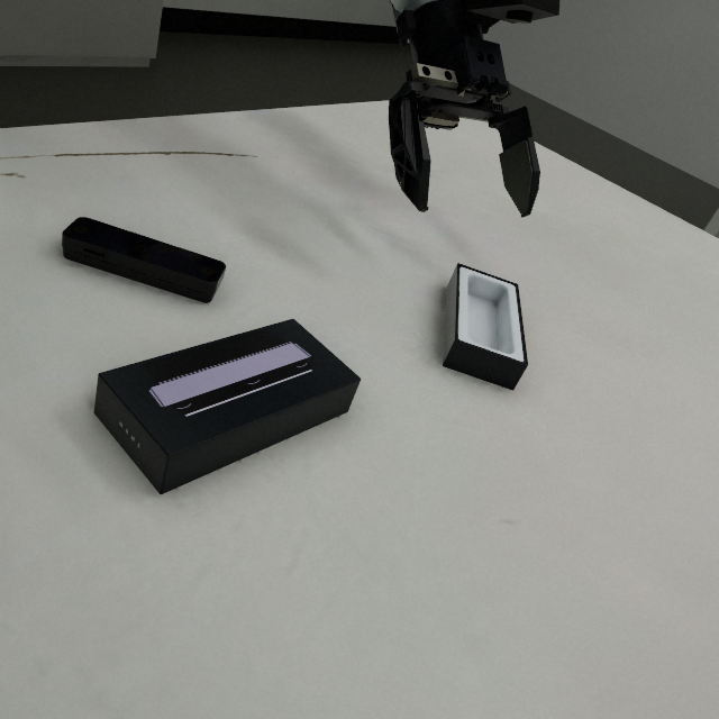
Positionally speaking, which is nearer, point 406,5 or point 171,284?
point 171,284

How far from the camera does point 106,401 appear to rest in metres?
0.29

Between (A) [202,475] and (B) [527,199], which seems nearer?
(A) [202,475]

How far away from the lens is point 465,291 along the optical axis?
1.508ft

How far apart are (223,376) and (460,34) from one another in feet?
0.96

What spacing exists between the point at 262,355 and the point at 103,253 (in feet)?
0.39

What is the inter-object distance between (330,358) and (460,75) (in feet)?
0.72

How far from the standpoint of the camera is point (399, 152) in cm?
43.6

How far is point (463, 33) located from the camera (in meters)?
0.45

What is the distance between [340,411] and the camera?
0.35 meters

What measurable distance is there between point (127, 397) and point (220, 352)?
0.06 meters

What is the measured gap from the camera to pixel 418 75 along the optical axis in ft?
1.41

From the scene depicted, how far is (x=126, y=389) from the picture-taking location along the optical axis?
11.26 inches

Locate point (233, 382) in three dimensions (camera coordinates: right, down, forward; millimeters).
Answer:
(-57, 10, 310)

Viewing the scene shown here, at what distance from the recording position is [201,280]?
0.38 metres

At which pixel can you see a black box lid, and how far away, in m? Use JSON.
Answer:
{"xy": [246, 416], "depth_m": 0.296}

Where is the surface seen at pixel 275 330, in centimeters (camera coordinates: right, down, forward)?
(-4.3, -1.5, 35.1)
